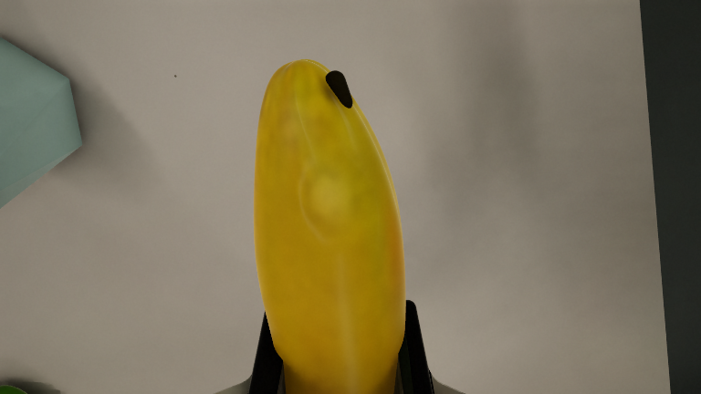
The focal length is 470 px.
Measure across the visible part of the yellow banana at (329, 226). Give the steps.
Physical size ~ 3.0 cm
Edge pixels: (253, 229), (401, 224)
Size in the image = sqrt((401 - 253)**2 + (229 - 224)**2) = 148 px
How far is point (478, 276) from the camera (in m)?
0.356
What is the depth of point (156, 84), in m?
0.266
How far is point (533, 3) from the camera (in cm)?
23.9
